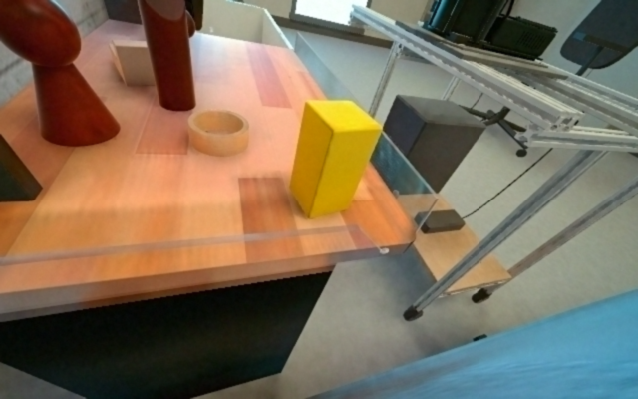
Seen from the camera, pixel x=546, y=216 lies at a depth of 125.4 centimeters.
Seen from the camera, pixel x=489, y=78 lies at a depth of 29.7 centimeters.
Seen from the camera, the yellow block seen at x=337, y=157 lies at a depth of 12.1 centimeters.
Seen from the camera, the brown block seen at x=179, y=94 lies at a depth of 19.3 centimeters.
